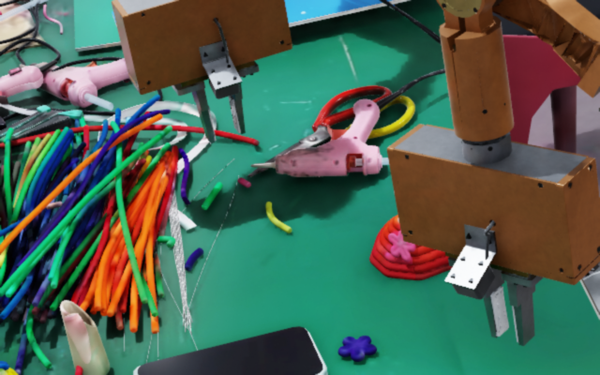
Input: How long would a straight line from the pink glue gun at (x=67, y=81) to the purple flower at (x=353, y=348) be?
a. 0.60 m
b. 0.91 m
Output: a. 0.60 m
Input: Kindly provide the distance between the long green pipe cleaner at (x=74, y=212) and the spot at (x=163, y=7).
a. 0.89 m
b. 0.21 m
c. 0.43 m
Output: b. 0.21 m
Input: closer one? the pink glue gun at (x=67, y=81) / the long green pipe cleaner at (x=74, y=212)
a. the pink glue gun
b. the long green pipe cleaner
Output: b. the long green pipe cleaner
